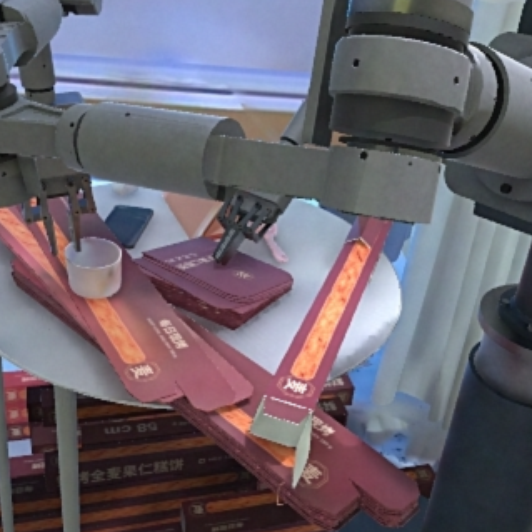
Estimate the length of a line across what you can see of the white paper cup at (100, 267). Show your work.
True size ≈ 7.2 cm
Opposite edges: (67, 267), (121, 267)
Apparent size = 121 − 67 = 54 px
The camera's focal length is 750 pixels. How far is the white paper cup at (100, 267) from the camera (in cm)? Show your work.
Depth = focal length × true size / apparent size = 750 × 7.2 / 54 = 100.0 cm
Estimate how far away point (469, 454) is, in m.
0.97
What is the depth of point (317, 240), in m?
1.35
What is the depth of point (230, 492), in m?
1.67
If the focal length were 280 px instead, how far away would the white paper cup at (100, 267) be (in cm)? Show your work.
Depth = focal length × true size / apparent size = 280 × 7.2 / 54 = 37.3 cm
